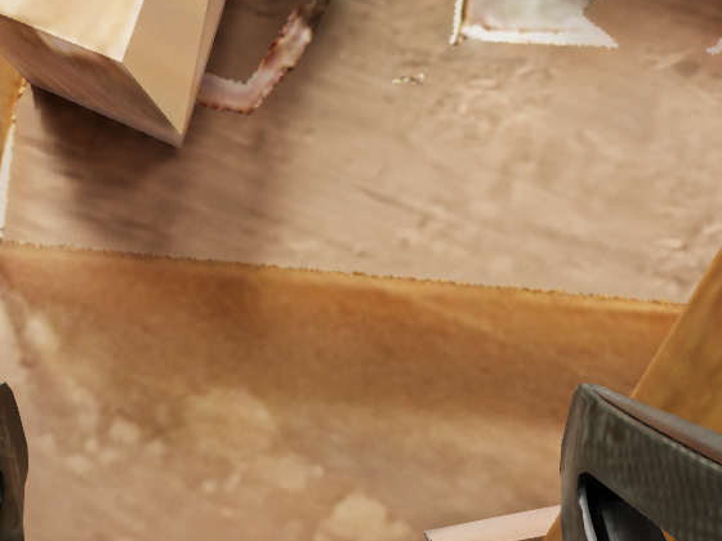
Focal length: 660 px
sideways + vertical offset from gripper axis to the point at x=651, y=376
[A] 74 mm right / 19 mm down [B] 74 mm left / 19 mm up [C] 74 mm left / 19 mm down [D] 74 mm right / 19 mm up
A
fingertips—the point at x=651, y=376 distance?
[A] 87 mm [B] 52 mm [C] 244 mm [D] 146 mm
A
